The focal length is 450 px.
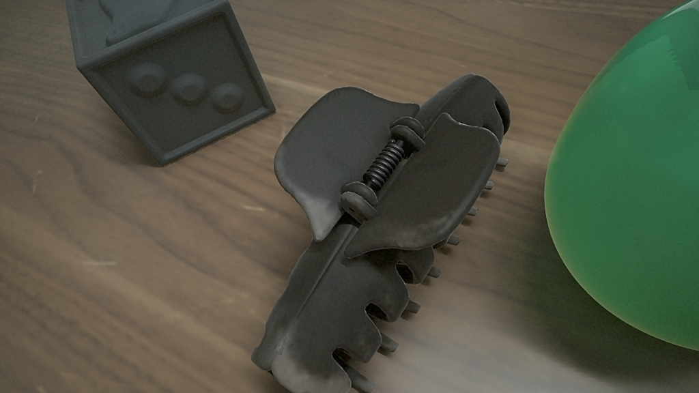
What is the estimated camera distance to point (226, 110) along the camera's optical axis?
0.592 feet

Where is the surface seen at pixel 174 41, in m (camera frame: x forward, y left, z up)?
(0.152, 0.060, 0.053)

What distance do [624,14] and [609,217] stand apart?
0.146 meters

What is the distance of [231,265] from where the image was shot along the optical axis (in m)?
0.153

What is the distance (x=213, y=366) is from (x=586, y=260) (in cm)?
10.6

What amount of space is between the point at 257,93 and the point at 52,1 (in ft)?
0.674

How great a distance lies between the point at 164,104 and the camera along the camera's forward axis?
0.549ft

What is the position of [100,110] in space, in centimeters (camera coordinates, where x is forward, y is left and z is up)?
(21.5, 12.0, 4.1)

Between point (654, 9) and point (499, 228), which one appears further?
point (654, 9)

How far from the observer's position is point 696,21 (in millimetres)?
75

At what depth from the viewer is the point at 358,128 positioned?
0.112 m

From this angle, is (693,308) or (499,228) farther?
(499,228)

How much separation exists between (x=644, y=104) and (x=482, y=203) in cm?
7.5

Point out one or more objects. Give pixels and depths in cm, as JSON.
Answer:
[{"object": "dark gray block", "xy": [162, 69], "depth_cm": 15.7}]

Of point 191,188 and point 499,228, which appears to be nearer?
point 499,228

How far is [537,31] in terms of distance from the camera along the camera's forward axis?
0.191m

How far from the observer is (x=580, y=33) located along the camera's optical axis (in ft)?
0.610

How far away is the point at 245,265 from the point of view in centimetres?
15.2
